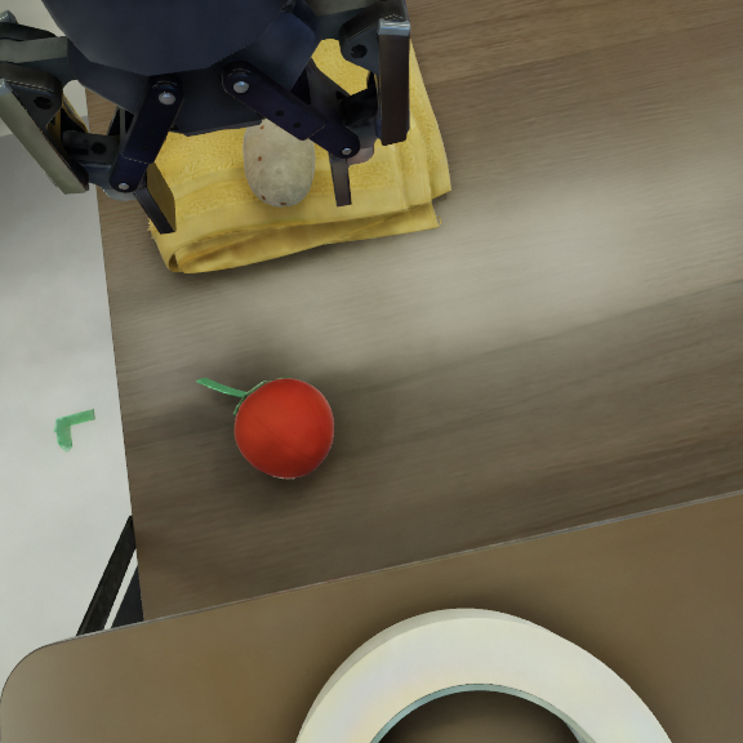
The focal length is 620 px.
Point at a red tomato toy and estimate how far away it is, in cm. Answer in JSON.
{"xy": [302, 439], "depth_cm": 30.0}
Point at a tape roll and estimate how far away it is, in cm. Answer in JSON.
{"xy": [418, 653], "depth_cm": 17.3}
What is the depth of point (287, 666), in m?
0.197
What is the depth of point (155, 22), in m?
0.158
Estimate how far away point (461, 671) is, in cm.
17.1
